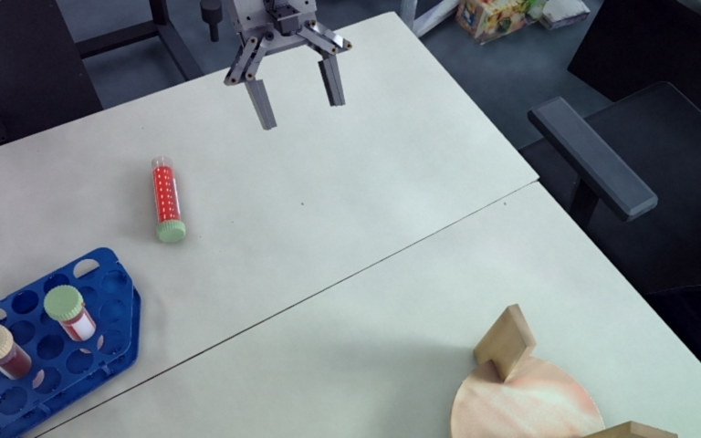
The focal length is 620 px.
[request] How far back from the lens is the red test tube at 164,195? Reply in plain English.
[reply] It's 79.1 cm away.
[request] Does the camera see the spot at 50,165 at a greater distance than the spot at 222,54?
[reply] no
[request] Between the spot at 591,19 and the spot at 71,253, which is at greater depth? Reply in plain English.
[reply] Farther: the spot at 591,19
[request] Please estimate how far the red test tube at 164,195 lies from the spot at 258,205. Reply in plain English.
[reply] 12.2 cm or so.
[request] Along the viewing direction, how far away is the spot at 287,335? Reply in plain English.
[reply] Approximately 74.2 cm.
